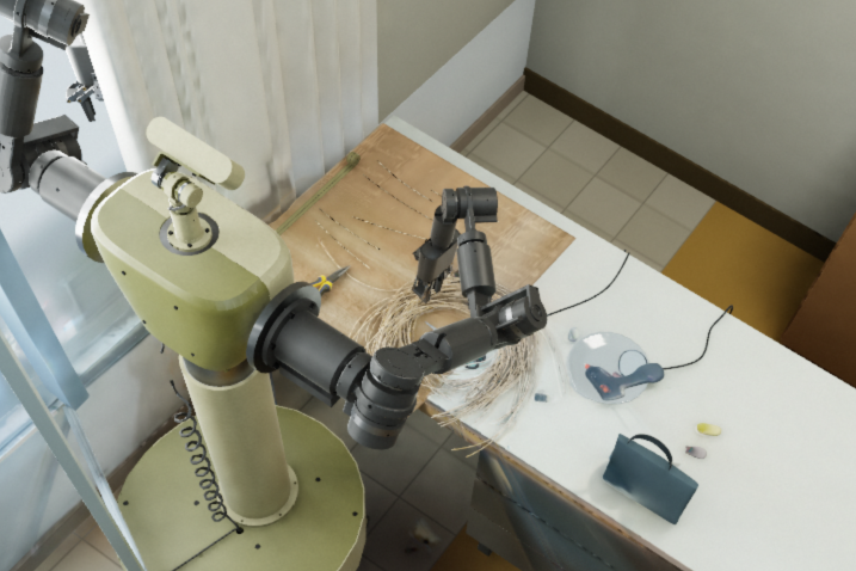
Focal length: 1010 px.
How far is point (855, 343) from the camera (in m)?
3.02
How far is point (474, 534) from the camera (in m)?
2.62
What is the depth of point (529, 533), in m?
2.41
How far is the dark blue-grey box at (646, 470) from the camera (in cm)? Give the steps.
Physical size: about 18.4 cm
Edge pixels: (613, 450), (691, 498)
Size in pixels = sqrt((691 - 613)^2 + (498 - 450)^2) = 92 px
Distance = focal length * physical size / size in pixels = 1010 * 18.4 / 92 = 202.0 cm
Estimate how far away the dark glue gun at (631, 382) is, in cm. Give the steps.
Physical size: about 14.7 cm
Edge pixels: (591, 382), (655, 382)
Size in pixels = 655 - 591 = 64 px
Distance = focal length * physical size / size in pixels = 1010 * 14.7 / 64 = 232.0 cm
